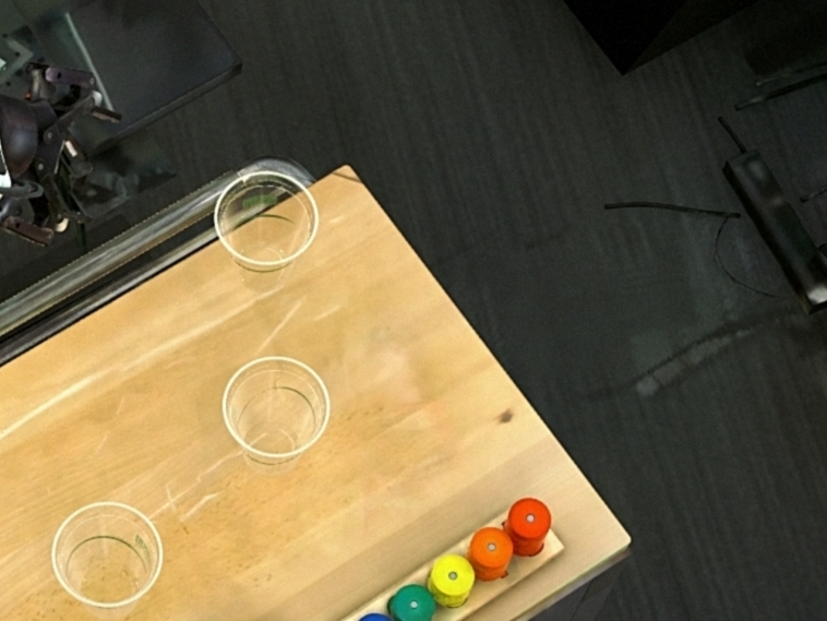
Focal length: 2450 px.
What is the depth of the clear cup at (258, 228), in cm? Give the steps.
Real size ≈ 10.4 cm
Edges: (233, 268), (292, 178)
Apparent size = √((292 − 233)² + (268 − 178)²) = 108 px
Depth = focal length × real size ÷ apparent size = 2450 × 10.4 ÷ 108 = 235.9 cm
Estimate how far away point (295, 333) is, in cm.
228.2
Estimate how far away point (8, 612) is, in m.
2.174
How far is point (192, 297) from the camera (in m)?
2.299
